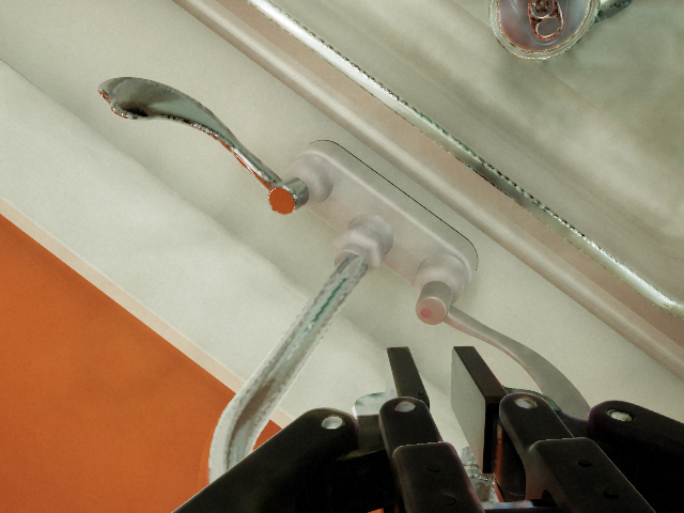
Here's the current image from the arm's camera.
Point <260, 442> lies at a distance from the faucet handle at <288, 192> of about 5.7 inches.
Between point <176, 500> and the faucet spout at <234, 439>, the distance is 4.3 inches.
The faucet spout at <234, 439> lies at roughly 6.9 inches from the camera.
